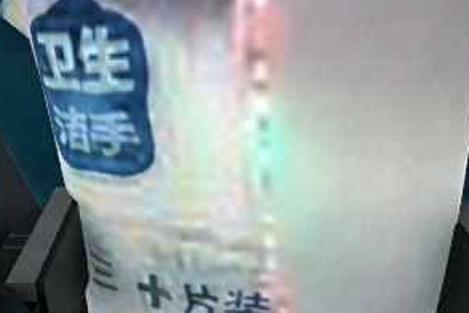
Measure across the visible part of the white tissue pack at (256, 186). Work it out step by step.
Actual size: about 7.9 cm
Edge pixels: (67, 188), (462, 185)
Apparent size = sqrt((462 - 67)^2 + (188 - 185)^2) = 395 px
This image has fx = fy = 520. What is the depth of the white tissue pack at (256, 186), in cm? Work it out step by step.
Depth = focal length * actual size / apparent size = 520 * 7.9 / 395 = 10.4 cm
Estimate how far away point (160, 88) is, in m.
0.093
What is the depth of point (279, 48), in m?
0.085
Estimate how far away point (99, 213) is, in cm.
10.8
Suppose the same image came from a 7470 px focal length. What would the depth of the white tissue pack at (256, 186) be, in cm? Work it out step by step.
Depth = focal length * actual size / apparent size = 7470 * 7.9 / 395 = 149.4 cm
